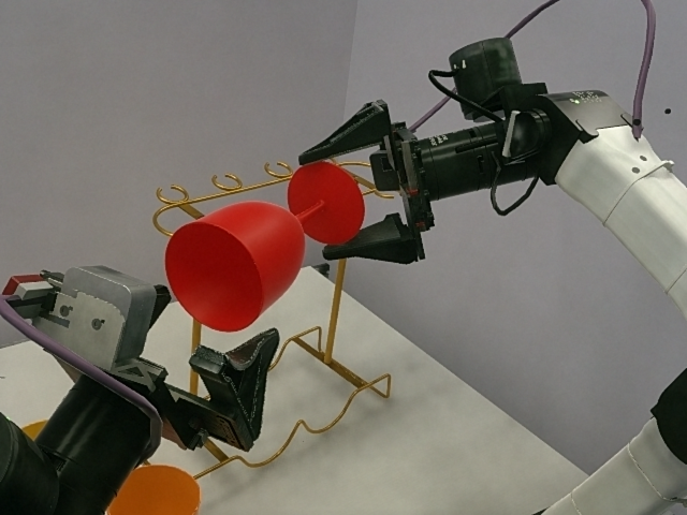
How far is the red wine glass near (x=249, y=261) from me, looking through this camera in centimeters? 62.0cm
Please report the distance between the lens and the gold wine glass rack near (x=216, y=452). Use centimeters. 93.0cm
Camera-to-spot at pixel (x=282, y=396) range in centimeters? 111.0cm
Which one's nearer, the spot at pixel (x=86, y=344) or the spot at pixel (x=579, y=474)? the spot at pixel (x=86, y=344)
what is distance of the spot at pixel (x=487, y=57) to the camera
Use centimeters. 69.0cm
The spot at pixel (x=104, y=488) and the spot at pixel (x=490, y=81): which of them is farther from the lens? the spot at pixel (x=490, y=81)
